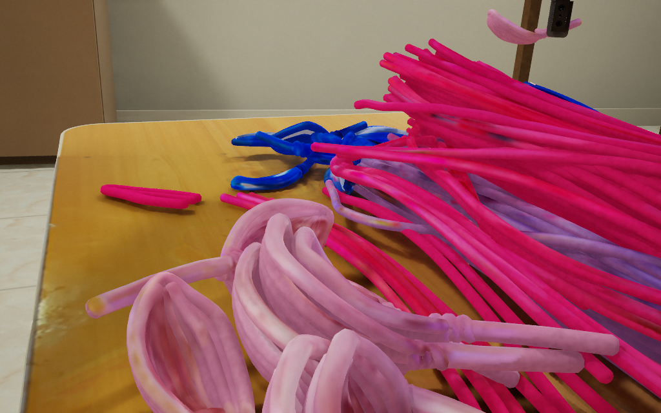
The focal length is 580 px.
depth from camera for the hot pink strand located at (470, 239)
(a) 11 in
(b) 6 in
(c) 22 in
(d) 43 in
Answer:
a
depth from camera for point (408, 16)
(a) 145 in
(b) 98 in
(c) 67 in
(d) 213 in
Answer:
b
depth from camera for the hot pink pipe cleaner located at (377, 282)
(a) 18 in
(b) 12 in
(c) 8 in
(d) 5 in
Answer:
b
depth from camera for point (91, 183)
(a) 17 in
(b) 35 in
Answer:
a
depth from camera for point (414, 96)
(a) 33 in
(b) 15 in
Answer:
b
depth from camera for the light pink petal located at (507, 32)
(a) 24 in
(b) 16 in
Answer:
a
